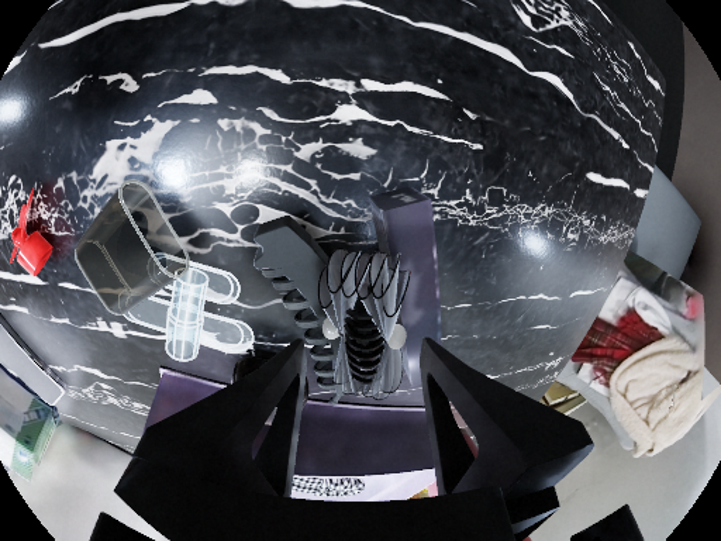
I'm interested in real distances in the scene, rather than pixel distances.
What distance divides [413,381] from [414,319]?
5.1 cm

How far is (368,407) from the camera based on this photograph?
19.7 cm

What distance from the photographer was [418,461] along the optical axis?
0.167 metres

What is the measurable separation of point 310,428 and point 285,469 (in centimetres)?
9.2

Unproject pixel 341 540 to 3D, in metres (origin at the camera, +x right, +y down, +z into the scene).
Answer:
(-0.003, 0.040, 0.028)

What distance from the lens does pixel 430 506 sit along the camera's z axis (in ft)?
0.103

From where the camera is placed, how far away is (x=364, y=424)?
182mm

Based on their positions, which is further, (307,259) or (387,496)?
(387,496)

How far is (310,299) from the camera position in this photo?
124mm

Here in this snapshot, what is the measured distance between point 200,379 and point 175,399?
23 mm

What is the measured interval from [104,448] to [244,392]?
0.317m

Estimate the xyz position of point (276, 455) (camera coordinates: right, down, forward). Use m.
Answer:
(-0.029, 0.065, 0.080)

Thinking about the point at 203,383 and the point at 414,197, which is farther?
the point at 203,383

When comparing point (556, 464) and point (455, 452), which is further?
point (455, 452)

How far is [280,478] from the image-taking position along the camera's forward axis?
75mm

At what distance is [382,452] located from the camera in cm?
16.5

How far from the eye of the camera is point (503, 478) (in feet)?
0.133

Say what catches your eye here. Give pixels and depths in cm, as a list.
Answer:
- smoky grey plastic holder (149, 255): 8.6 cm
- clear plastic clip (227, 334): 13.7 cm
- red toy propeller (42, 254): 7.7 cm
